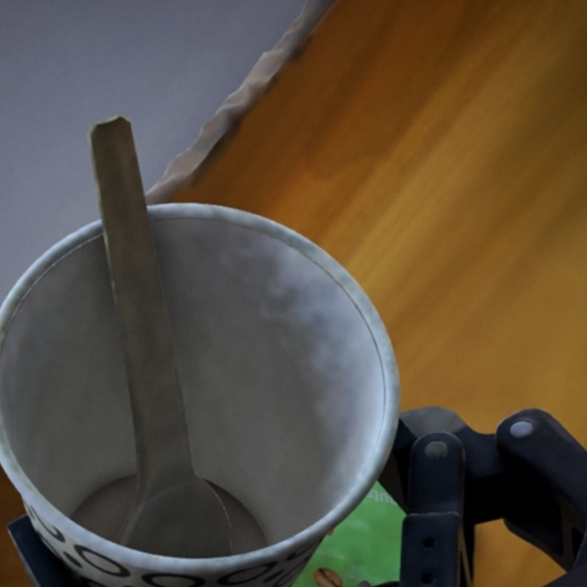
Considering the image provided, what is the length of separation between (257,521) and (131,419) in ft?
0.152

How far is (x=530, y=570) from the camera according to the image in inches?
26.63

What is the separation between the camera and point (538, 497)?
425mm

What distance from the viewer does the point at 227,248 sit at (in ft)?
1.426

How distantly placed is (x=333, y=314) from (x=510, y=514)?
60 millimetres

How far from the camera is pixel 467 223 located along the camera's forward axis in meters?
0.743

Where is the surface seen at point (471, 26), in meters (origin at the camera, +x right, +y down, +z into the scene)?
(0.073, -0.110, 0.783)

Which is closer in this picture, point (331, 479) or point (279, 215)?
point (331, 479)

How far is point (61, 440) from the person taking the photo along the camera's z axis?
0.471m

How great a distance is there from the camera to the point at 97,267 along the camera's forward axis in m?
0.430

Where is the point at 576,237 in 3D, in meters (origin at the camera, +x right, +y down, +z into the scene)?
(0.111, -0.022, 0.741)

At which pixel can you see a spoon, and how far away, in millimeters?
(168,506), 467 millimeters

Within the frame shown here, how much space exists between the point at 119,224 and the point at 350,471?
0.252 feet

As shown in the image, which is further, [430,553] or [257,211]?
[257,211]

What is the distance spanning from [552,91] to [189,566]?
1.425 feet

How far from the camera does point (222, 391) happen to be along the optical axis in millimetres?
479

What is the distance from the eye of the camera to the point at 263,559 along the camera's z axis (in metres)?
0.384

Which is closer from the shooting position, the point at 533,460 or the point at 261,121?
the point at 533,460
